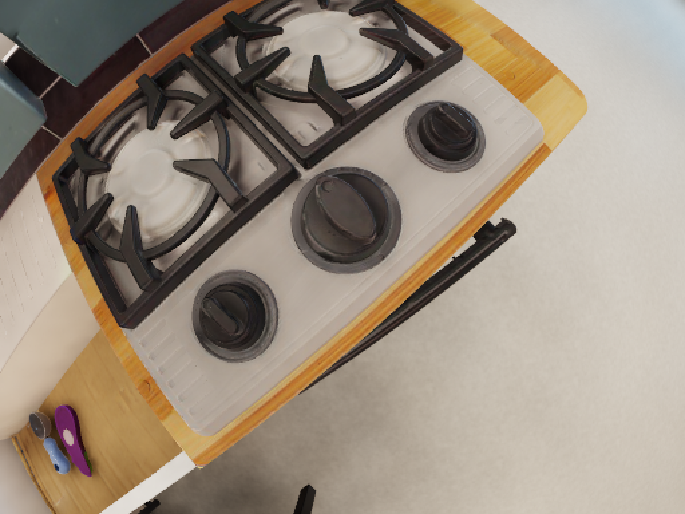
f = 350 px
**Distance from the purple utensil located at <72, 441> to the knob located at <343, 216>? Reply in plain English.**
Measured in 3D, the distance from the knob located at <343, 216> to the purple utensil located at <72, 441> is 37.6 cm.

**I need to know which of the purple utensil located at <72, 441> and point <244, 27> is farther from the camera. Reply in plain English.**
Between the purple utensil located at <72, 441> and point <244, 27>, the one lying at greater depth is the purple utensil located at <72, 441>.

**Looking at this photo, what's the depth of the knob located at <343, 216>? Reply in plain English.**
The depth of the knob located at <343, 216> is 16.0 cm.

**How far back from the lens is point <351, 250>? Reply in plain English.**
From the lens, point <351, 250> is about 16.7 cm away.

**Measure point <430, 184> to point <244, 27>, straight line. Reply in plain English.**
The real-world distance between point <430, 184> and point <244, 27> is approximately 16.0 cm.

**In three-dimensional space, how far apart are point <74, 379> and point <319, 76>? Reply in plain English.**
Point <74, 379> and point <319, 76> are 37.6 cm apart.

